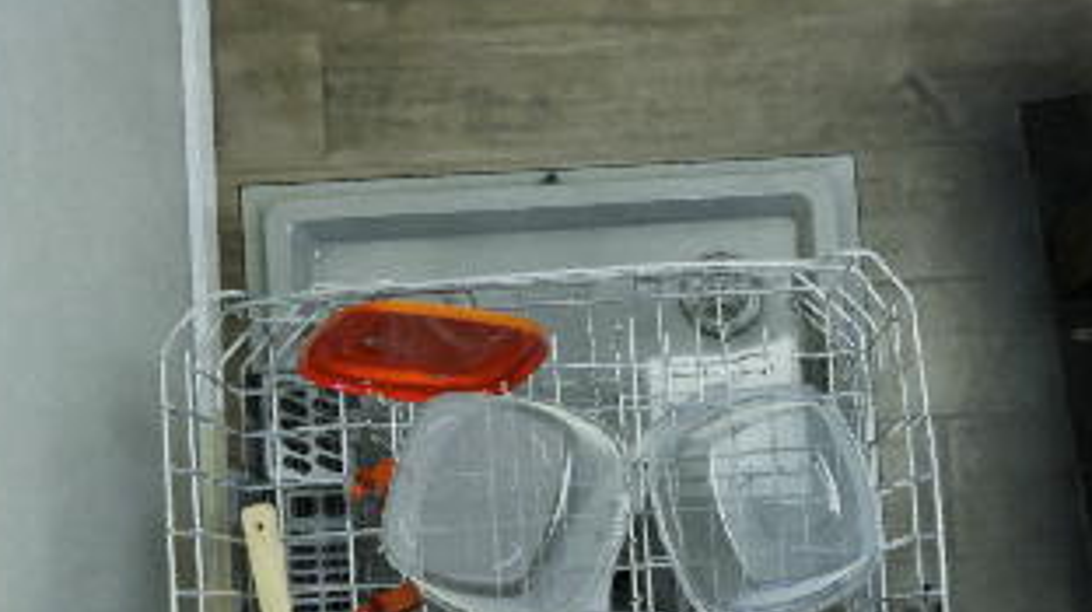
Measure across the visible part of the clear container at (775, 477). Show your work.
Actual size ~ 16.1 cm
Opposite edges: (661, 539), (867, 471)
Size in pixels = sqrt((867 - 661)**2 + (539 - 471)**2) = 217 px
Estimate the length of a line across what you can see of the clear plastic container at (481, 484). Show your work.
Actual size ~ 17.0 cm
Opposite edges: (392, 480), (622, 538)
Size in pixels = sqrt((622 - 392)**2 + (538 - 480)**2) = 237 px
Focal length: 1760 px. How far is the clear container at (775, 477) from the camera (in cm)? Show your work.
Distance = focal length * actual size / size in pixels = 1760 * 16.1 / 217 = 130.6 cm
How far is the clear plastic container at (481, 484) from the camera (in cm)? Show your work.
Distance = focal length * actual size / size in pixels = 1760 * 17.0 / 237 = 126.2 cm
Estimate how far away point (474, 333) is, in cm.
127.3
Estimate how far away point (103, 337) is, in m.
1.447
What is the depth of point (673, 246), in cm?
173.3
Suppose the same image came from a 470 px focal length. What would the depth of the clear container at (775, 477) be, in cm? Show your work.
Distance = focal length * actual size / size in pixels = 470 * 16.1 / 217 = 34.9 cm
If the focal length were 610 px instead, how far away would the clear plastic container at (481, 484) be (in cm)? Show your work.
Distance = focal length * actual size / size in pixels = 610 * 17.0 / 237 = 43.8 cm
